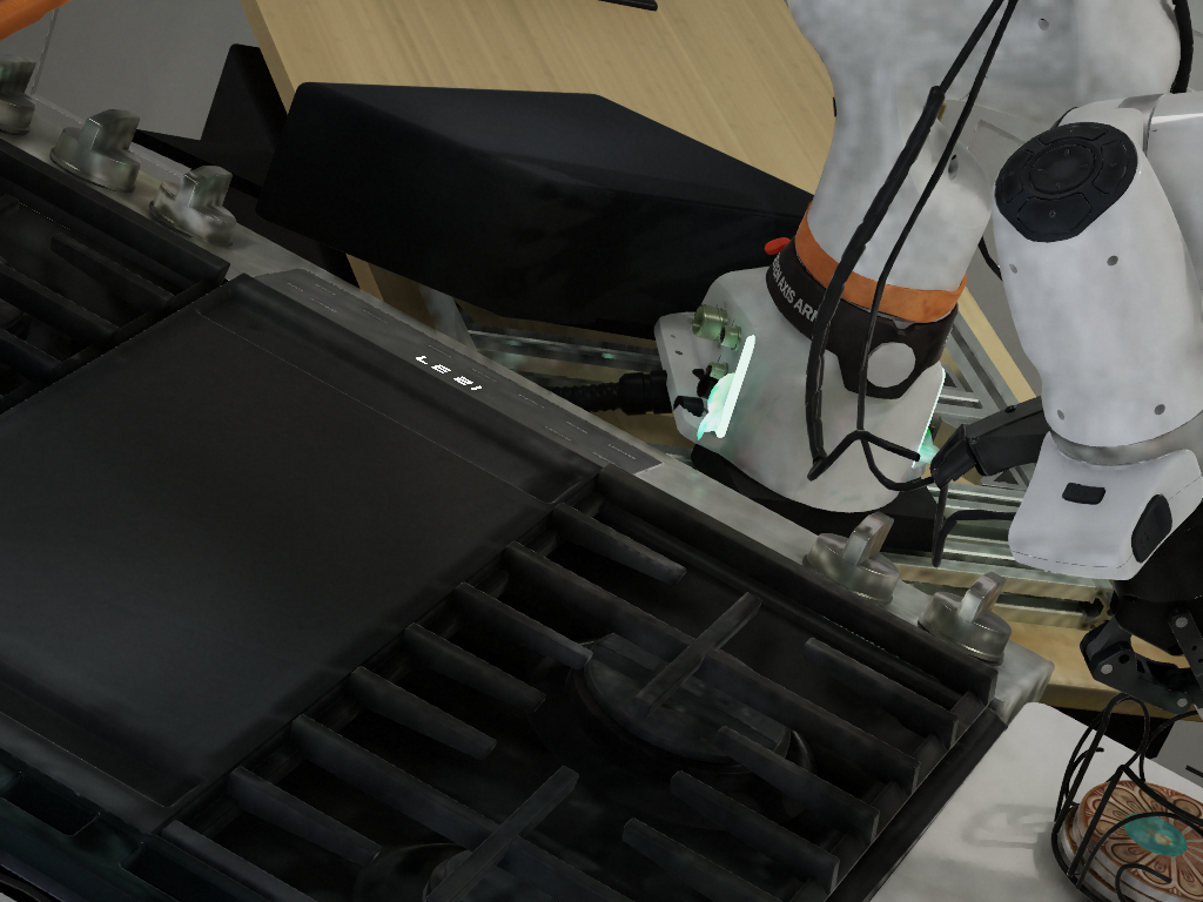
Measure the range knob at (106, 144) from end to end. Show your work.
True span ≈ 4.5 cm
Opposite edges: (67, 128), (137, 157)
Span in the image = sqrt((137 - 67)^2 + (157 - 128)^2) = 76 px
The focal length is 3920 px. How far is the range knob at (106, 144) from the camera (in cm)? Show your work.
Distance from the camera = focal length * true span / span in the image = 3920 * 4.5 / 76 = 232.1 cm
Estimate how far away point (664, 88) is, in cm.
318.2
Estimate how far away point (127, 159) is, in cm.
233.2
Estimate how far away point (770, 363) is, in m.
2.544
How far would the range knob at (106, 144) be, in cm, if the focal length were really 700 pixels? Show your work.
Distance from the camera = focal length * true span / span in the image = 700 * 4.5 / 76 = 41.4 cm
